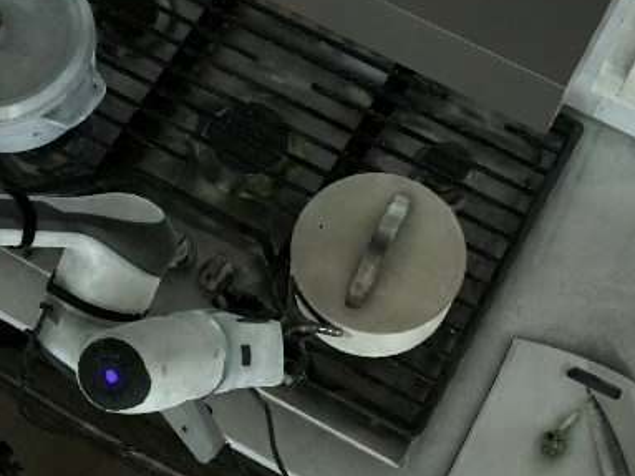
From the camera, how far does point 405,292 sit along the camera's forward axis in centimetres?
140.2

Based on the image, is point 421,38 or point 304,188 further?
point 304,188

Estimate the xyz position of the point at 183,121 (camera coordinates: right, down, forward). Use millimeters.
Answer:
(-182, -157, 1681)

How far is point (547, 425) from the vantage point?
150.5cm

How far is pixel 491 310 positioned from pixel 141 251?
58.0 centimetres

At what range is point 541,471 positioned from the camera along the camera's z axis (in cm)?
148.2

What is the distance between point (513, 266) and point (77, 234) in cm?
66.6

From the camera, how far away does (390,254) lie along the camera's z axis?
1.420 meters

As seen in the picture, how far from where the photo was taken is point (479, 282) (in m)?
1.536

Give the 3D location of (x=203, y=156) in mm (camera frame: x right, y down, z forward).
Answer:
(-153, -108, 1653)

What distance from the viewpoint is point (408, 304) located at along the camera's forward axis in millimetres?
1397

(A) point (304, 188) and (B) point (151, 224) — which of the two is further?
(A) point (304, 188)

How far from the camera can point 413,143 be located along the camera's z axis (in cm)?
167.7

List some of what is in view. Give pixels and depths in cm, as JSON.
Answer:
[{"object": "cream pot lid", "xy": [385, 254], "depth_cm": 142.0}, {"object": "light blue lidded pot", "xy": [35, 133], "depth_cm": 153.5}, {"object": "hob grate", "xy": [571, 140], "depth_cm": 161.6}]

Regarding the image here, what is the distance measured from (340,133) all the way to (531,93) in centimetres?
92.9

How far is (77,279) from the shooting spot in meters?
1.158

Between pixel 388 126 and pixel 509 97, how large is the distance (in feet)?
3.003

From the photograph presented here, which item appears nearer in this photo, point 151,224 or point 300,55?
point 151,224
